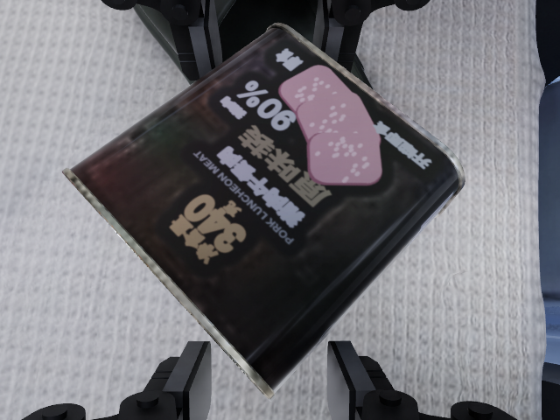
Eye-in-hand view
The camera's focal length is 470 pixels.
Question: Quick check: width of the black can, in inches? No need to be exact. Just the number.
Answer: 4

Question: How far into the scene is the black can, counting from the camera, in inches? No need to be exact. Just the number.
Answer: 5

